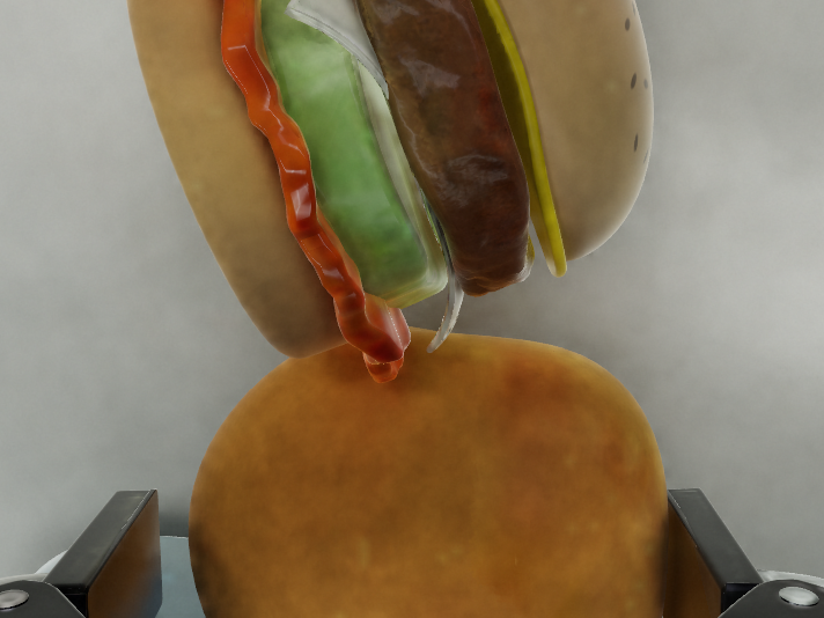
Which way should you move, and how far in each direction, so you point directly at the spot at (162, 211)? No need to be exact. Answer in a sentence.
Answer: The offset is 5 cm to the left and 5 cm up.
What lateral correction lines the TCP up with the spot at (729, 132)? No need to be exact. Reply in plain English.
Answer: 6 cm to the right to line up with the spot at (729, 132).
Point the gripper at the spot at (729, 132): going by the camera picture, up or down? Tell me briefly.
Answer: Up, in its own frame.
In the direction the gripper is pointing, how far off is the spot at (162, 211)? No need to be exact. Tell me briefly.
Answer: Something like 3 cm.
